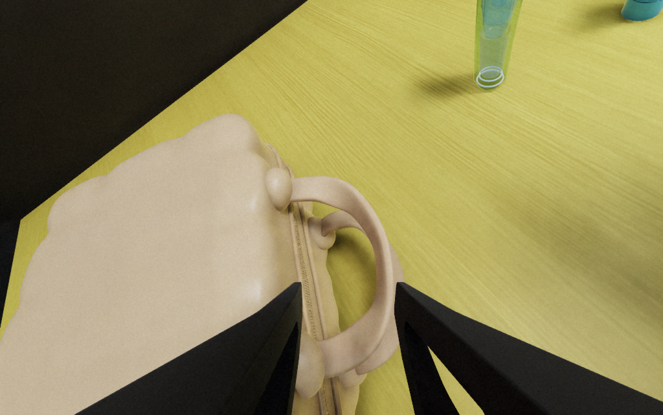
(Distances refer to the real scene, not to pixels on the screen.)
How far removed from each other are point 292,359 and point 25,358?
21.1cm

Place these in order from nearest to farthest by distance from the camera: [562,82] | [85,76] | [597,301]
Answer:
[597,301]
[562,82]
[85,76]

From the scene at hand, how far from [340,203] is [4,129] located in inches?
22.23

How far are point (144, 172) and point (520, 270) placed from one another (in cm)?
32.1

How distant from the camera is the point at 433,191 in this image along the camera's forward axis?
0.294 metres

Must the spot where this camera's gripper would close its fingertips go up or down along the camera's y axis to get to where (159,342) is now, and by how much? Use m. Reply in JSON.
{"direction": "down", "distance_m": 0.038}

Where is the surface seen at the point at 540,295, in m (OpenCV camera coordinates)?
(0.164, 0.069, 0.222)

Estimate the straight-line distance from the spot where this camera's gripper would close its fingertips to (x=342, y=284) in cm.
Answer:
17.8

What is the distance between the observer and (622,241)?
0.219 metres

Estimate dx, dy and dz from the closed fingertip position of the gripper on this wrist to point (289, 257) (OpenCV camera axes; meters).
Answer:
(-0.036, 0.001, 0.092)

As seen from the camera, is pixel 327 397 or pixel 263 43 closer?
pixel 327 397

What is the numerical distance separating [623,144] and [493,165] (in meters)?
0.103

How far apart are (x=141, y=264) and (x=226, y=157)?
0.091 metres

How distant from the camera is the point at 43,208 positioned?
575 mm

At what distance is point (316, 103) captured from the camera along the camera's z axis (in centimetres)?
42.5

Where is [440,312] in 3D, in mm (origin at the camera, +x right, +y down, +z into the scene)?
(28, 27, 72)

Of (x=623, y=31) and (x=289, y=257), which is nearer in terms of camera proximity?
(x=289, y=257)

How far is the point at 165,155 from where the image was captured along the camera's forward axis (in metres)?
0.236

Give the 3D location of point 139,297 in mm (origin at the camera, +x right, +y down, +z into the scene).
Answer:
(-116, 54, 171)

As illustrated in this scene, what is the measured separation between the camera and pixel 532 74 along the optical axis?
31.7cm

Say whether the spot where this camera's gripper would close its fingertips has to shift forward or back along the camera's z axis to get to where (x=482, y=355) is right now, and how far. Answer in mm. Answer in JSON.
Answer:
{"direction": "back", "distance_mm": 58}

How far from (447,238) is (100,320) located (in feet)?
0.886

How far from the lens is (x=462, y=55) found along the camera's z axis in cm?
36.7

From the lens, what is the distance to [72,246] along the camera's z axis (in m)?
0.220

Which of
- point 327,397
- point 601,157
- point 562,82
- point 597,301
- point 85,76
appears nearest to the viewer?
point 327,397

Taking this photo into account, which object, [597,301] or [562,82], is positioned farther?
[562,82]

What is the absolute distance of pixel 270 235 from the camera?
7.08 inches
